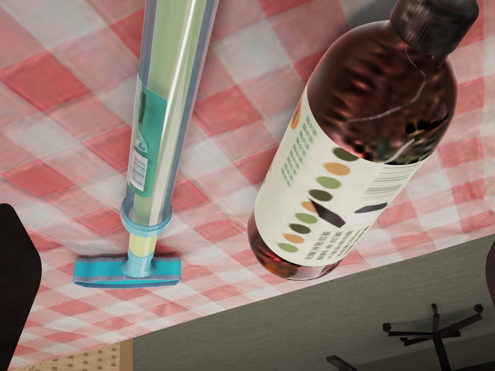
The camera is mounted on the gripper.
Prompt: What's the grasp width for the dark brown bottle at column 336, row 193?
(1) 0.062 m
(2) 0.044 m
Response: (1)

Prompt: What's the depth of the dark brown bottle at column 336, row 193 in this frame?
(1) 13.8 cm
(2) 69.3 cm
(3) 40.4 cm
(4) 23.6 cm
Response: (4)

